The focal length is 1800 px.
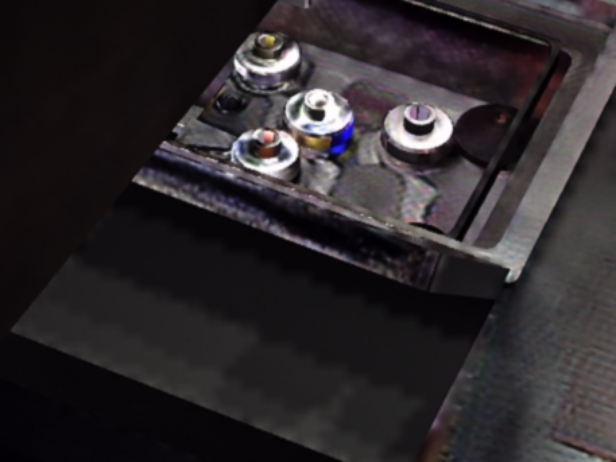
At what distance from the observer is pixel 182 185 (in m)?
0.439

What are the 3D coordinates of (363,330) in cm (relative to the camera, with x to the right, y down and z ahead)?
(1.6, 2.9, 51.7)

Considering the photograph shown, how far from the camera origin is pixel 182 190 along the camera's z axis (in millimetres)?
439

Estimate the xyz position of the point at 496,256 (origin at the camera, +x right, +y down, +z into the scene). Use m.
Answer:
(0.056, 0.008, 0.536)

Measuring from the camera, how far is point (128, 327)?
0.513m

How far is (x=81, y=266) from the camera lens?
1.737 feet

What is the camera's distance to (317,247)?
0.430 meters

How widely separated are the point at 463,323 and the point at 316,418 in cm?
5.6

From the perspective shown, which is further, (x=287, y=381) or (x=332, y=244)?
(x=287, y=381)

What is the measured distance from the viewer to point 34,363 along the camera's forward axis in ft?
1.693

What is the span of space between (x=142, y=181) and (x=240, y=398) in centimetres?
8.4

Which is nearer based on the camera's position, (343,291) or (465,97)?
(343,291)

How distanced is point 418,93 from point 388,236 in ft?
0.760

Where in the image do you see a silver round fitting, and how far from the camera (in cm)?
(264, 54), 64.7 cm

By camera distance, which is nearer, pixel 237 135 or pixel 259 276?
pixel 259 276

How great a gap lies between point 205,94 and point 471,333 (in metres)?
0.226

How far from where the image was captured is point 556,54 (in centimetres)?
61.6

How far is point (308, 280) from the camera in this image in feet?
1.737
